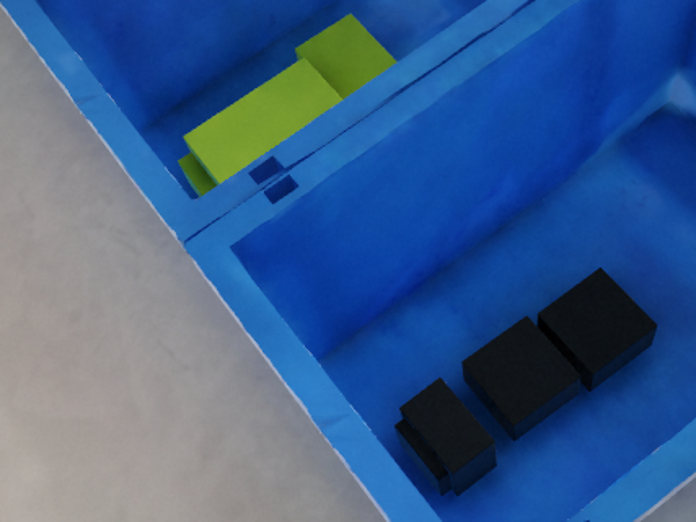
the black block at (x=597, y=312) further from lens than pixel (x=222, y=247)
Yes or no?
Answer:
Yes.
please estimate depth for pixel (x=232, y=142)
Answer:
About 42.9 cm.
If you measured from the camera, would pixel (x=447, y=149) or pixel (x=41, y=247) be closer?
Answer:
Pixel (x=447, y=149).
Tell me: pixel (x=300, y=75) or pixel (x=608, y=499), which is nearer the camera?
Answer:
Pixel (x=608, y=499).
